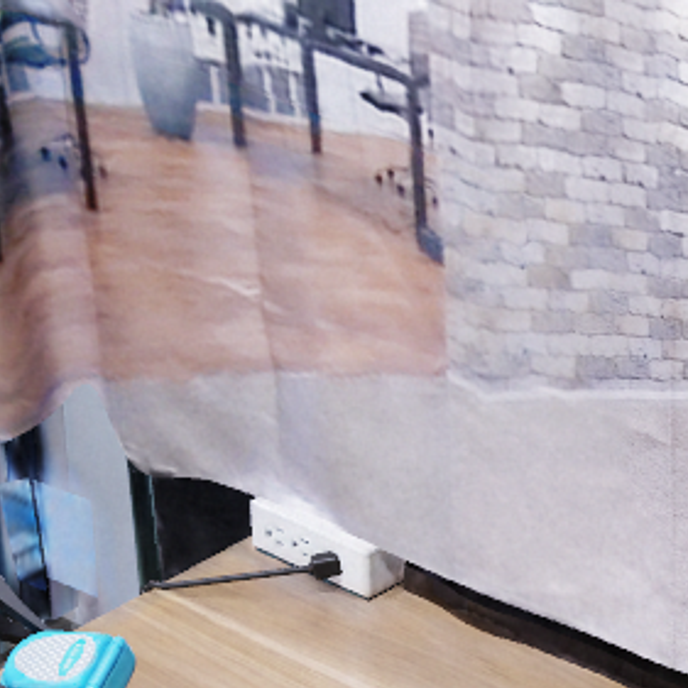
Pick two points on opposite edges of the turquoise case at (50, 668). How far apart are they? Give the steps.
True size ≈ 8.6 cm
Edge pixels: (4, 666), (132, 674)
Size in the image = √((132 - 4)² + (674 - 666)²) = 128 px
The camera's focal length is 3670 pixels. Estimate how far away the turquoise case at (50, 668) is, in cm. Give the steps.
Depth = focal length · true size / size in the image = 3670 · 8.6 / 128 = 246.6 cm
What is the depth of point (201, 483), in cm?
324.6
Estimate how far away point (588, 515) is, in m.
2.88
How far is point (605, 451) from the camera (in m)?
2.84
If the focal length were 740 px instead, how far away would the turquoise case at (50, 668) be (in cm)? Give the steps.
Depth = focal length · true size / size in the image = 740 · 8.6 / 128 = 49.7 cm
